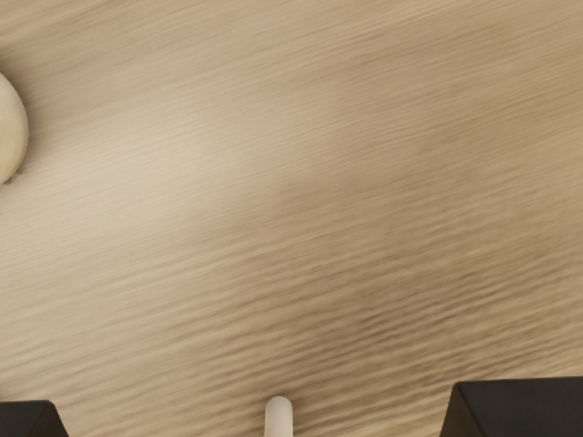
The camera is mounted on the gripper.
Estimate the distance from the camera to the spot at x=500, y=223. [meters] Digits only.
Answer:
0.170
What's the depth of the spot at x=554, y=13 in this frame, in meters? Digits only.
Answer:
0.157
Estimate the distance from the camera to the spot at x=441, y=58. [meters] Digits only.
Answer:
0.159
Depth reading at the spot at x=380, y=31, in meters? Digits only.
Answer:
0.158
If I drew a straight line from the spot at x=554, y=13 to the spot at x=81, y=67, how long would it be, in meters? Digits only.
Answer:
0.143
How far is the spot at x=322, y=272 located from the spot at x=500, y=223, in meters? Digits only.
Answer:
0.060
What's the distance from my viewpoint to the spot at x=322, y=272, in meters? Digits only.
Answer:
0.172
